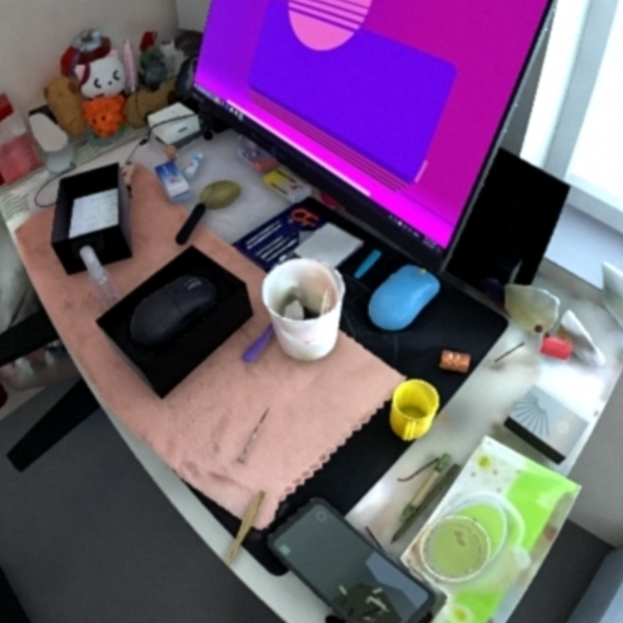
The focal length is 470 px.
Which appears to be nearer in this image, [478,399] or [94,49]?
[478,399]

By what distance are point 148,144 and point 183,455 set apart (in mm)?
675

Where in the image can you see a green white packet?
(528,493)

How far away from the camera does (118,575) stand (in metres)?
1.049

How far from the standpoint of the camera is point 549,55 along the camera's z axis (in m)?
0.445

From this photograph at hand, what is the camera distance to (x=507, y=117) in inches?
14.83

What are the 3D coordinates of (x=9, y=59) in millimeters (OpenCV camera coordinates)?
(-685, -497, 770)

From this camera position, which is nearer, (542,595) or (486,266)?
(486,266)

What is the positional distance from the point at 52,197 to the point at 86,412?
51.3cm

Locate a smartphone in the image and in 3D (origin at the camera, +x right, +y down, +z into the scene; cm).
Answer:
(327, 564), at (0.7, 25.2, 42.1)

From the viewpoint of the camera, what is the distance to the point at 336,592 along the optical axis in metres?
0.401

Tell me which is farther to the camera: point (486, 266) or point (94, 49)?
point (94, 49)

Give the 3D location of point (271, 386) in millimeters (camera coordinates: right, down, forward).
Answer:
(-49, 91, 564)

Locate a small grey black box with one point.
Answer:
(545, 424)

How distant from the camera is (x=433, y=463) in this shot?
1.622ft

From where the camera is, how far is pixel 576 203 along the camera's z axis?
0.684 metres

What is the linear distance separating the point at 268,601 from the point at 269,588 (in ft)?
0.044

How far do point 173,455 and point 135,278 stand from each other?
0.288 meters

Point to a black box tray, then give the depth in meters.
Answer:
(183, 350), 0.543 meters

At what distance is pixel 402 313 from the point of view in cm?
58.5

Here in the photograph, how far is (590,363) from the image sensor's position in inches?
21.33
